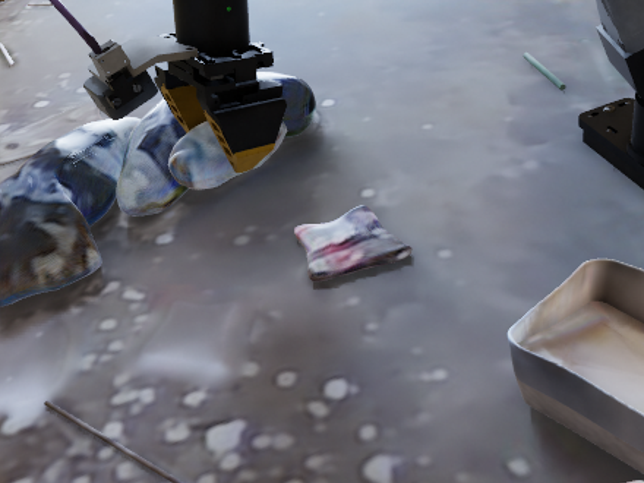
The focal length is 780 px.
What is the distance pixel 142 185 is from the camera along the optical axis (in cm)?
80.8

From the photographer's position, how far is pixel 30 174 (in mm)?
813

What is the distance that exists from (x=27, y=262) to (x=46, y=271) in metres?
0.018

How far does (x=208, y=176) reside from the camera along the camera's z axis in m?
0.632

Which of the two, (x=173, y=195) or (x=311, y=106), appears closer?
(x=173, y=195)

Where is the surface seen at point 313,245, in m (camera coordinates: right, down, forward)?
(-0.007, 0.003, 0.747)

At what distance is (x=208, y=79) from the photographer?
1.945ft

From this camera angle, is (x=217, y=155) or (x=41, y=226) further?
(x=41, y=226)

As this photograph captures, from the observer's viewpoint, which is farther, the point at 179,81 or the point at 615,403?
the point at 179,81

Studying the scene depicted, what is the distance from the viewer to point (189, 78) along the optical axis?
594 millimetres

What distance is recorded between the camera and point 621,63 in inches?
26.10

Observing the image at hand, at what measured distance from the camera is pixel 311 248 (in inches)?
29.40

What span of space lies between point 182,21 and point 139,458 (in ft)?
1.078

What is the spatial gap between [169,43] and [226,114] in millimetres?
75

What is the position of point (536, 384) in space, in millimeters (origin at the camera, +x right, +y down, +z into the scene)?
(148, 99, 536)

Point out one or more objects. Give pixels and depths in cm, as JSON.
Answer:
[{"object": "dark lumpy bag", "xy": [47, 204], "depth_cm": 78.1}]

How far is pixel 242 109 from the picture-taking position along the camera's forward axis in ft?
1.943
